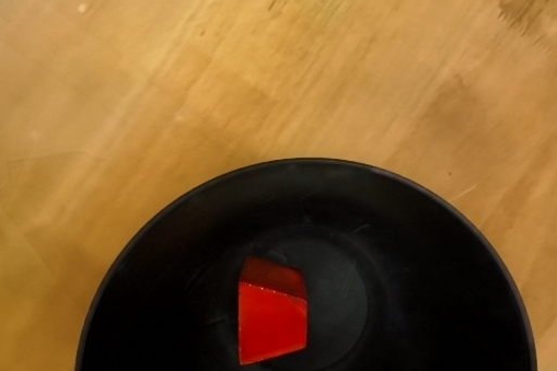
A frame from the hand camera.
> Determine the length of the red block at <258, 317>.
4.8 cm.
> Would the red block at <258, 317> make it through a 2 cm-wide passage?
Nope.
